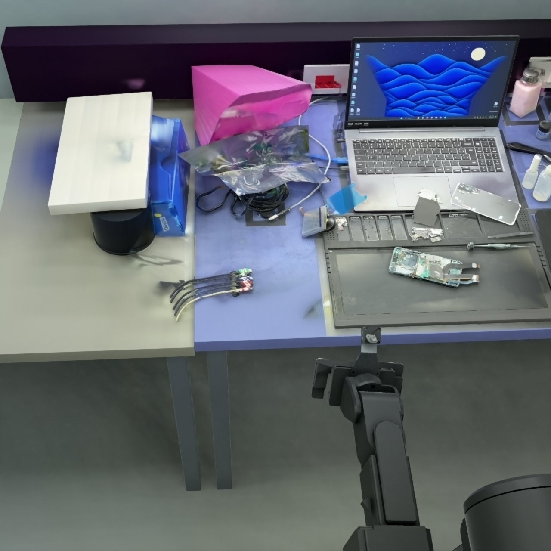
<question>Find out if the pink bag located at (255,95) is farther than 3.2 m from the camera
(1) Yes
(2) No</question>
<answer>2</answer>
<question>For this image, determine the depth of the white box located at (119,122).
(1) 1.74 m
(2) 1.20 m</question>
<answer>1</answer>
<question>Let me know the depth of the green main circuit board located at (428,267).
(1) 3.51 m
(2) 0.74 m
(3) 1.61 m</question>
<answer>3</answer>
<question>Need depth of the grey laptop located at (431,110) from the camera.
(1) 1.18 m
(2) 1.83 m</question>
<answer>2</answer>
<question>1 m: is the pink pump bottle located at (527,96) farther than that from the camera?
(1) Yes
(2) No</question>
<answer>1</answer>
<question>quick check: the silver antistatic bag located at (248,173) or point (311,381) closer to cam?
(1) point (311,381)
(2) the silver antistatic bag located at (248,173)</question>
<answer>2</answer>
